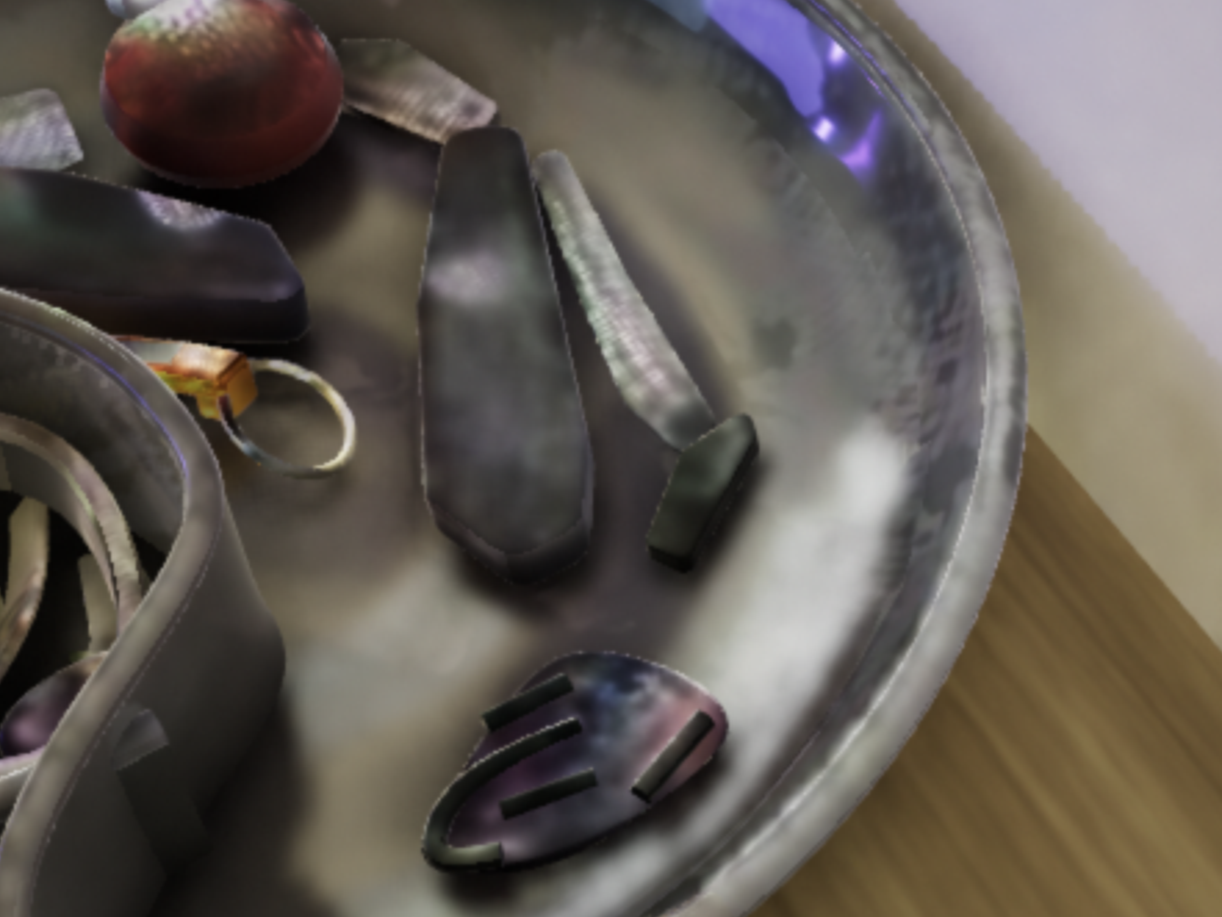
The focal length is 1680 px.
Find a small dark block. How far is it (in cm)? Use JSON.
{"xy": [707, 477], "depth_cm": 29.2}
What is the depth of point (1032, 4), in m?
0.281
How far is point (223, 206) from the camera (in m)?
0.334
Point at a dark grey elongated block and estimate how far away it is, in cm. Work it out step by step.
Pixel: (522, 364)
Edge pixels: (419, 358), (570, 352)
Size in the image = sqrt((570 - 419)^2 + (358 - 352)^2) = 151 px
Actual size ≈ 2.7 cm
Distance = focal length * actual size / size in the image = 1680 * 2.7 / 151 = 30.0 cm
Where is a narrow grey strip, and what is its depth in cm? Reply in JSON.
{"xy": [683, 422], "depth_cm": 30.5}
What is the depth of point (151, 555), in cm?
29.0
